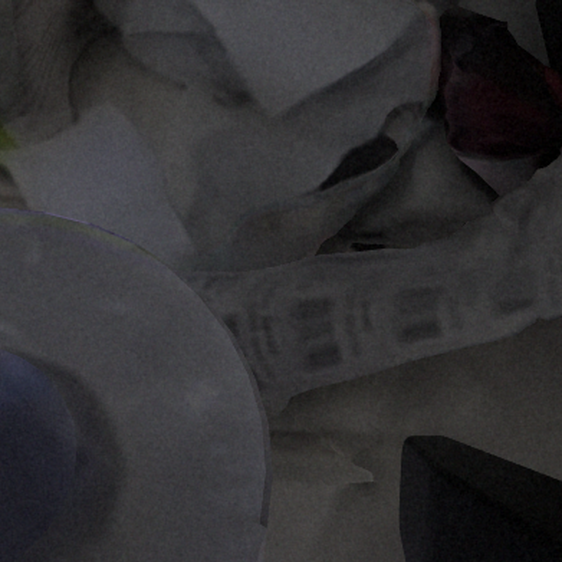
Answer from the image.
Looking through the wrist camera, the vertical separation between the gripper's forward line and the surface at (17, 532) is fifty-four millimetres down.
The left/right gap between the gripper fingers and the surface at (372, 477) measures fifty-three millimetres right.
From the current fingertip position, the surface at (75, 335) is reached by moving sixteen millimetres left, one millimetre up and fifty-three millimetres forward.
The camera sees the surface at (372, 477) at a depth of three hundred twenty-one millimetres.
